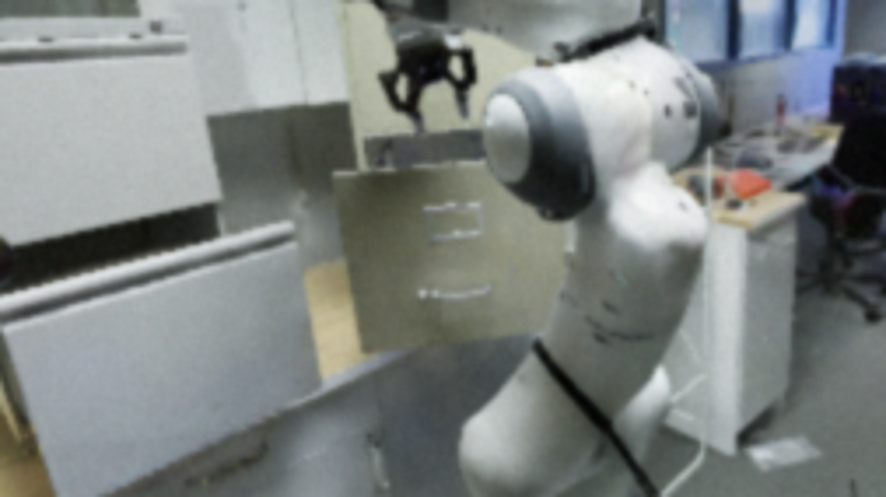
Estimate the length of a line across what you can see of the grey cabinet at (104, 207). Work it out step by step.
Physical size ≈ 69.6 cm
Edge pixels: (38, 18), (190, 450)
Size in the image = √((190 − 38)² + (450 − 18)²) = 458 px
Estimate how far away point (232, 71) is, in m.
1.65
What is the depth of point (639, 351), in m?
0.52
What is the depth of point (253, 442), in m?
1.15
